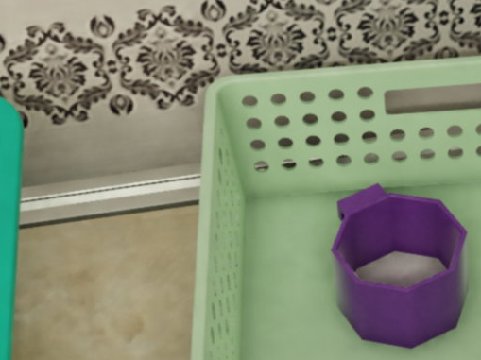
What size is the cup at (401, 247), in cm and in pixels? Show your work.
Real size ≈ 7.6 cm
Opposite edges: (389, 344), (409, 195)
Apparent size = √((409 - 389)² + (344 - 195)²) = 150 px
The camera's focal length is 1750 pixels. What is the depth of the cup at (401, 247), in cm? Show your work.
Depth = focal length · real size / apparent size = 1750 · 7.6 / 150 = 88.7 cm
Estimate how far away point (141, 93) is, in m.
0.963
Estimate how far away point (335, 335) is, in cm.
89.0
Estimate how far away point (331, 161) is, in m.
0.938
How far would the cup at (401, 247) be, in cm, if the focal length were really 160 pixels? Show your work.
Depth = focal length · real size / apparent size = 160 · 7.6 / 150 = 8.1 cm
